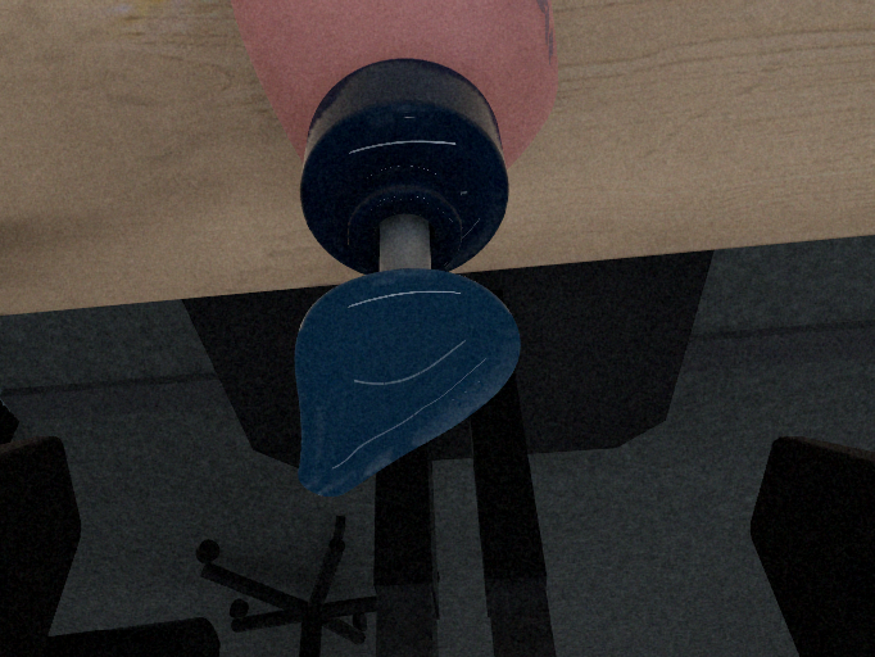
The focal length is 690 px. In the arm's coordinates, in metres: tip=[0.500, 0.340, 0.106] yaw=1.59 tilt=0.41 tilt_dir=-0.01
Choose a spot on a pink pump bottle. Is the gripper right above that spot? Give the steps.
Pink pump bottle: pixel (398, 187)
Going straight down, the gripper lands at: (414, 381)
Gap right in the picture ≈ -0.003 m
Gap up in the picture ≈ 0.007 m
Picture right, in the arm's axes = (cos(yaw), sin(yaw)) = (cos(1.59), sin(1.59)) = (-0.019, 1.000)
Picture up, in the arm's axes = (-sin(yaw), cos(yaw)) = (-1.000, -0.019)
Move = gap right × picture right + gap up × picture up = -0.003 × (-0.019, 1.000) + 0.007 × (-1.000, -0.019) = (-0.007, -0.003) m
Target = tip + move = (0.500, 0.340) + (-0.007, -0.003) = (0.493, 0.337) m
Length of the move = √((-0.007)² + (-0.003)²) = 0.008 m
Lined up (within 0.02 m)? 0.008 < 0.02, so yes
